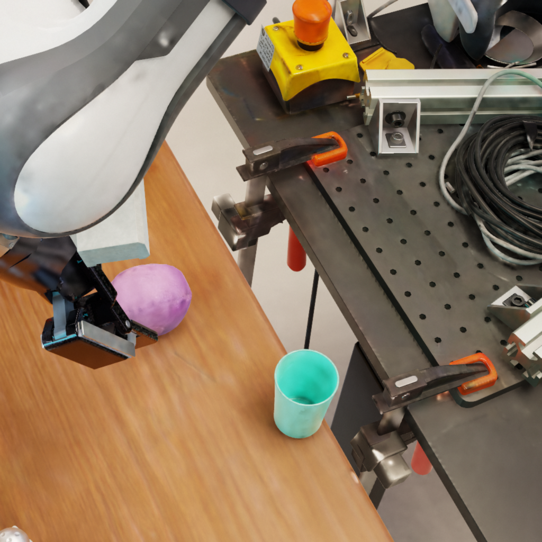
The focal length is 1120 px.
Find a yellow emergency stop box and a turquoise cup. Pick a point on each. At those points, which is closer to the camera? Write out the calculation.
Yellow emergency stop box: pixel (312, 39), depth: about 105.0 cm
Turquoise cup: pixel (293, 416), depth: about 84.8 cm
Comparison: 84.8 < 105.0
Closer: turquoise cup
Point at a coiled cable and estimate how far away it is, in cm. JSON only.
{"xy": [470, 118], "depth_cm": 105.3}
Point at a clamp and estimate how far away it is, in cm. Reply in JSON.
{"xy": [376, 445], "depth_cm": 93.5}
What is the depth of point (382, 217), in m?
1.019
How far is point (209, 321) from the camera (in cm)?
93.9
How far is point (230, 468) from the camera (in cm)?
86.5
